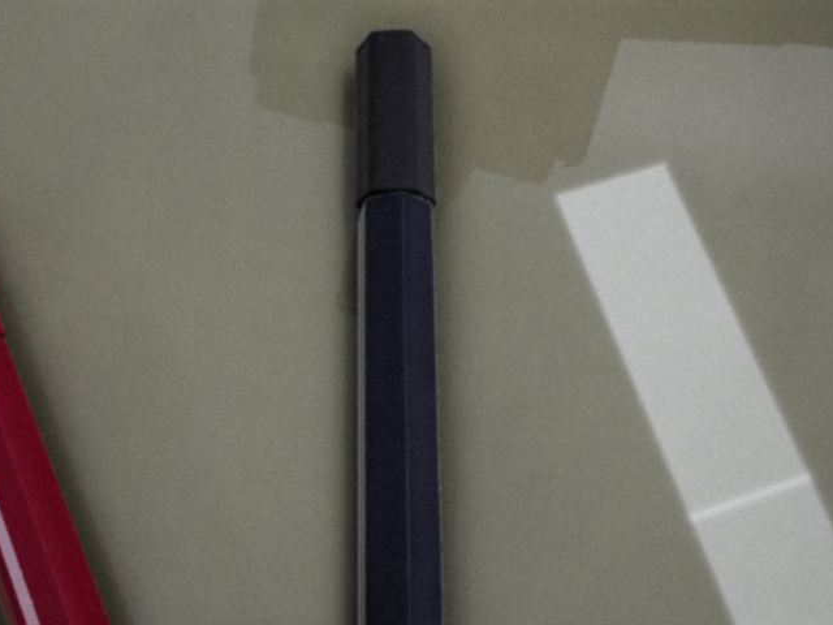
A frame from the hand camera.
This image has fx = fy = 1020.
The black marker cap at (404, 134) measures 0.011 metres across.
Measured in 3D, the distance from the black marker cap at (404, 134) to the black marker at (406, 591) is 0.062 metres.
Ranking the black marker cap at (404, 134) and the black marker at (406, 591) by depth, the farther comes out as the black marker cap.
